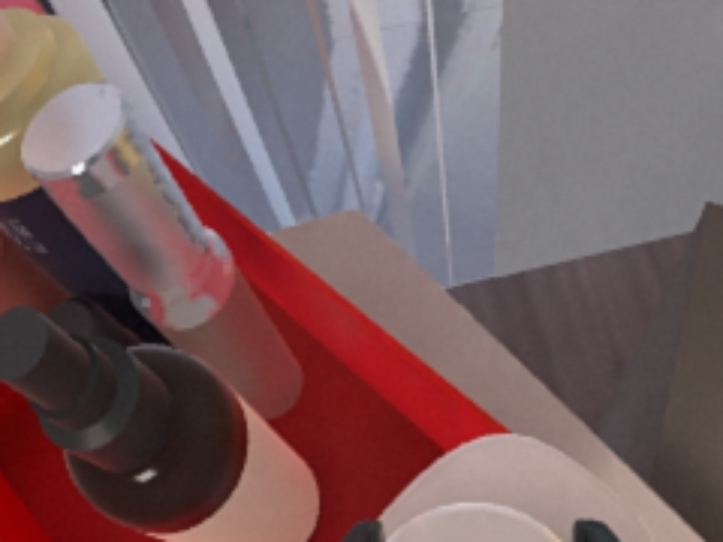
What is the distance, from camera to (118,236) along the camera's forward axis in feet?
0.518

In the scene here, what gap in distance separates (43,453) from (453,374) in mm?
219

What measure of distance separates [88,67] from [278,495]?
119 mm

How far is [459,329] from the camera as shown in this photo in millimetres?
418

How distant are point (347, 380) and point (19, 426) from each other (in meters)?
0.135

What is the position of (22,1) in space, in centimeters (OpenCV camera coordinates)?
(-11.2, -8.9, 22.4)

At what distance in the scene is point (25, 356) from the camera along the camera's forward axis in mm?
115

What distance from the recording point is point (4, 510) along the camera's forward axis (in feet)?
0.796

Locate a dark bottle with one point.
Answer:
(182, 498)

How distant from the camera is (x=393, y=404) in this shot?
0.260 metres

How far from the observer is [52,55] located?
162 mm

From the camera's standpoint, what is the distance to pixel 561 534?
0.356 feet

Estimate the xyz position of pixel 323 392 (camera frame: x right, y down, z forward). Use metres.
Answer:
(-0.014, 0.043, 0.268)

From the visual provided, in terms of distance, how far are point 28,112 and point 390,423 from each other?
0.520ft

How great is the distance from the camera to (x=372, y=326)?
0.633 feet
